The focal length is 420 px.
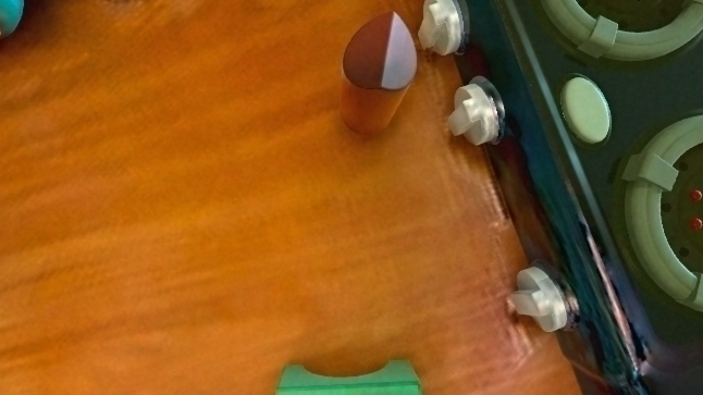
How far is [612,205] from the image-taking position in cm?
18.2

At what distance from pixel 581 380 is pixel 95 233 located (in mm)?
251

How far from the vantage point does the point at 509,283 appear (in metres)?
0.219

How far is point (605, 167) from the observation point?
0.183m

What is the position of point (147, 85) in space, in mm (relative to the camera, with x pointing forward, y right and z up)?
(217, -107, 59)

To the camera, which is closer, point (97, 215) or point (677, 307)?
point (677, 307)

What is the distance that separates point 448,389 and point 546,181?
112mm

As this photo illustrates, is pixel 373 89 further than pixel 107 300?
No

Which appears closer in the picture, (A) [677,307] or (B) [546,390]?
(A) [677,307]

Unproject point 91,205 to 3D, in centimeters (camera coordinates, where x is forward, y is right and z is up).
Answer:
(21.2, -13.2, -0.4)

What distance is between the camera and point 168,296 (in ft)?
0.693

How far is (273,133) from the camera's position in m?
0.219

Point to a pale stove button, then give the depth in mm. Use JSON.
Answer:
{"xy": [595, 124], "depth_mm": 180}

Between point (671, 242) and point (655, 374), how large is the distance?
5.4 cm

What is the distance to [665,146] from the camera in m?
0.177

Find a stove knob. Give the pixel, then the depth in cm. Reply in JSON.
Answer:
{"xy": [446, 32], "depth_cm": 19.8}

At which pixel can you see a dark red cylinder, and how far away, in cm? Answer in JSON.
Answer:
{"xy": [382, 86], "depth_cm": 14.4}

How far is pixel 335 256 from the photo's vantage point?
0.216 metres

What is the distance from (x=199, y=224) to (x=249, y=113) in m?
0.062

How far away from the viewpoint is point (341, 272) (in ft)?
0.708
